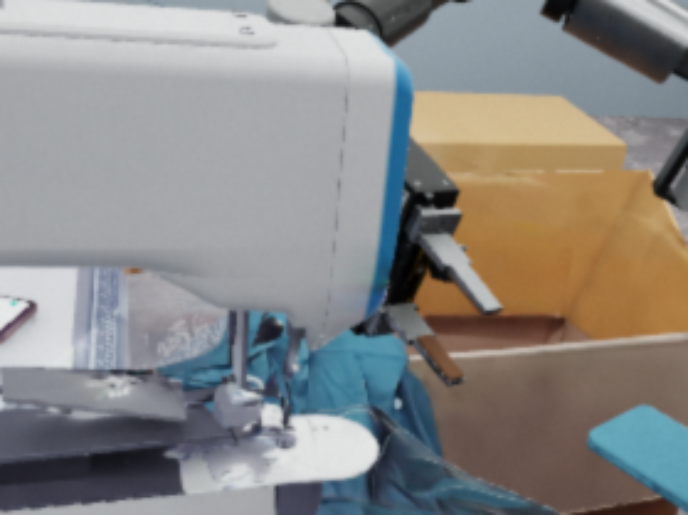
> quick check: the point at (30, 444) or the point at (208, 72) closer to cam?
Closer: the point at (208, 72)
> What's the z-distance of the white industrial sewing machine near (213, 171) from the camera?
46.8 cm from the camera.
> Please determine whether the point at (62, 181) is closer to the camera than the point at (297, 402). (Y/N)
Y
> Of the blue rounded rectangle near (674, 469) and the point at (536, 486), which is a longer way from the camera?
I think the point at (536, 486).
> So how far away from us is the point at (154, 220) in this picture?
Somewhere near 47.4 cm.
> How far off is the point at (107, 30) from whoever took this picture?
Maybe 44.5 cm.
> How far apart are the white industrial sewing machine near (213, 171) and the blue rounded rectangle near (674, 469) in real space, point to point?
They're about 28.0 cm apart.
